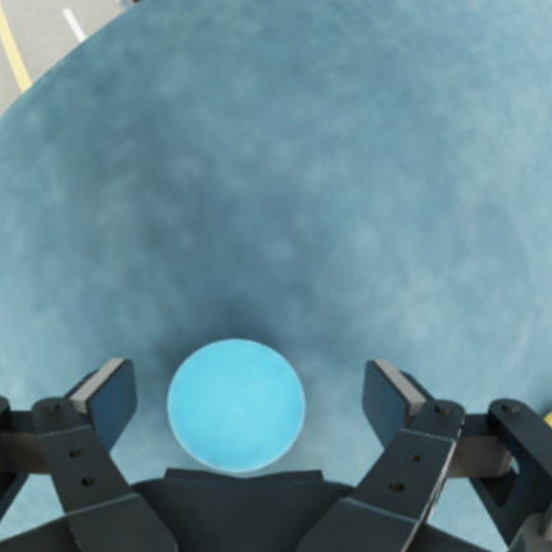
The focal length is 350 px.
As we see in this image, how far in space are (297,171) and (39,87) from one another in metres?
0.133

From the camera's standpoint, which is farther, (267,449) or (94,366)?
(94,366)

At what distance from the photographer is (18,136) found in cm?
12.7

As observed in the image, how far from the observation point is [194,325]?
0.474ft

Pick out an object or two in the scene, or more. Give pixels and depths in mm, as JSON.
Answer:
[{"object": "blue ball", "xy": [226, 424], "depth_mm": 99}]

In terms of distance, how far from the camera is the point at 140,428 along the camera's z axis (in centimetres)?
15.0

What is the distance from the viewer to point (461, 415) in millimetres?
76

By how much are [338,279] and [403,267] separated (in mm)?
30

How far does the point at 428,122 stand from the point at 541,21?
0.131 meters

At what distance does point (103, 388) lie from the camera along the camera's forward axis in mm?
92

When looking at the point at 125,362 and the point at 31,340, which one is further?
the point at 31,340

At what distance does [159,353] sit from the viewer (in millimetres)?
145

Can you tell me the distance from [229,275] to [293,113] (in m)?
0.072

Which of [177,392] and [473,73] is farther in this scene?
[473,73]

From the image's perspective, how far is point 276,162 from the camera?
137 millimetres

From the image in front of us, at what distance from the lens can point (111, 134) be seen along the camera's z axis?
0.429 ft

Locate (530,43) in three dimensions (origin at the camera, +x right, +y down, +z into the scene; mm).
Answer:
(153, -130, 134)

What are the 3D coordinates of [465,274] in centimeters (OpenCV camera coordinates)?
(8.9, 0.1, 14.9)
